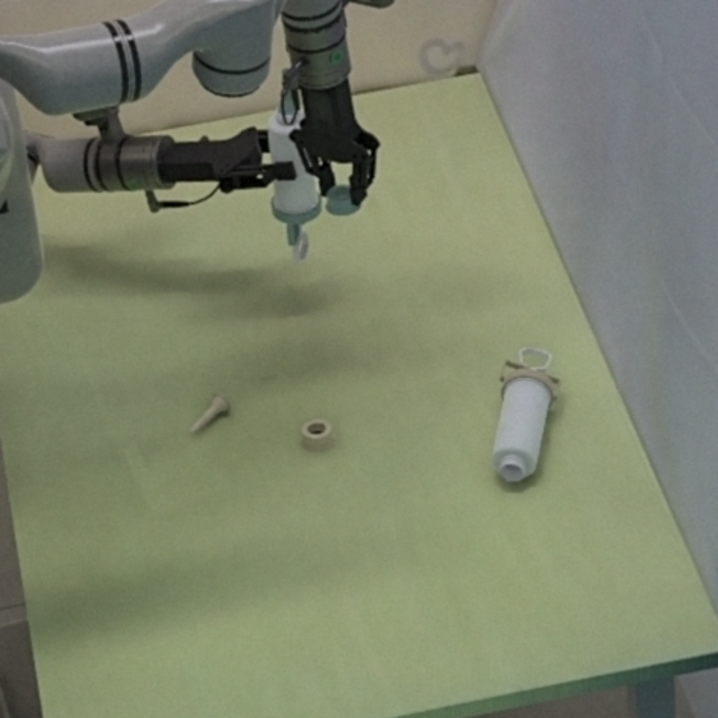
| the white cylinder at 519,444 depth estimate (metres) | 2.84 |
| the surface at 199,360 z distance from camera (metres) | 3.06 |
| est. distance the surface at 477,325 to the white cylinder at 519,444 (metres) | 0.25 |
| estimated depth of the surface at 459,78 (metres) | 3.44 |
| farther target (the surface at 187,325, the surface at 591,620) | surface at 187,325 |
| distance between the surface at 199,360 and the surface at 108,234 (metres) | 0.26 |
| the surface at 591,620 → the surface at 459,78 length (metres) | 0.93 |
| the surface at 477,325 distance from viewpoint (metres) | 3.06 |
